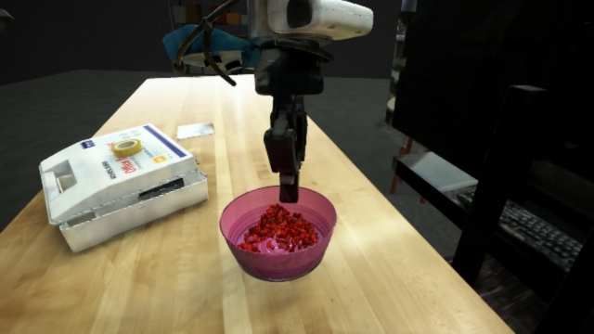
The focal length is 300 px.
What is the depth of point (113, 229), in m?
0.424
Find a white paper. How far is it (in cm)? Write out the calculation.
Pixel: (206, 127)
Edge pixels: (177, 133), (213, 127)
Size in pixels = √((213 - 177)² + (133 - 127)²) = 36 px
Real size ≈ 9.8 cm
Distance = focal length × real size / size in pixels = 300 × 9.8 / 36 = 81.7 cm
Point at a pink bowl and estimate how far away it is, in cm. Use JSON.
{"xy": [267, 268], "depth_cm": 26.8}
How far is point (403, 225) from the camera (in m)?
0.456
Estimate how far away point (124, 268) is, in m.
0.379
